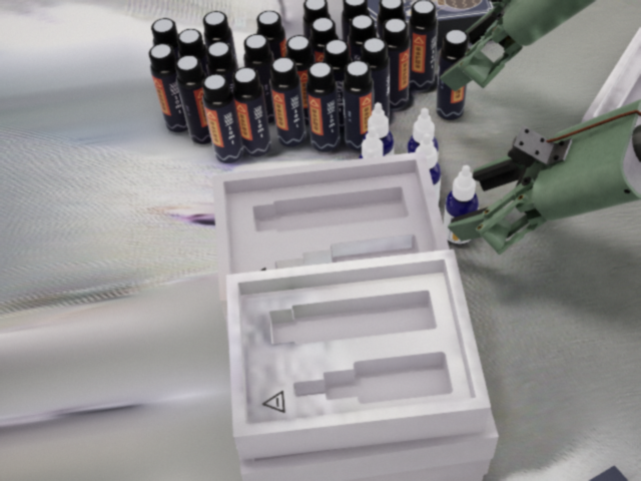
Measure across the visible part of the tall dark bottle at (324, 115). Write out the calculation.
Physical size ≈ 3.2 cm
Endpoints: (308, 117), (338, 114)
Size in pixels = √((338 − 308)² + (117 − 114)²) = 30 px
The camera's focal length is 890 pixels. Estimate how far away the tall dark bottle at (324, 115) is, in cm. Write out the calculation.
Depth = focal length × physical size ÷ size in pixels = 890 × 3.2 ÷ 30 = 94.9 cm
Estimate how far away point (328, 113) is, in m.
0.961
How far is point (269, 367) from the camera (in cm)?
64.8
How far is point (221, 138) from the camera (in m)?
0.974
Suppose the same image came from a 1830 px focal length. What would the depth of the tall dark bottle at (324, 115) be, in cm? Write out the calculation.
Depth = focal length × physical size ÷ size in pixels = 1830 × 3.2 ÷ 30 = 195.2 cm
